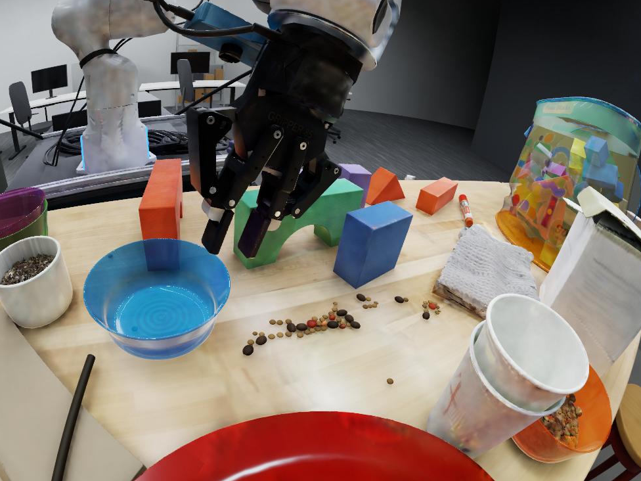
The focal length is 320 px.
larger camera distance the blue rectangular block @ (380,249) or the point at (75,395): the blue rectangular block @ (380,249)
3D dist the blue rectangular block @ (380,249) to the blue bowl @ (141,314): 24 cm
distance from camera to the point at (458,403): 17 cm
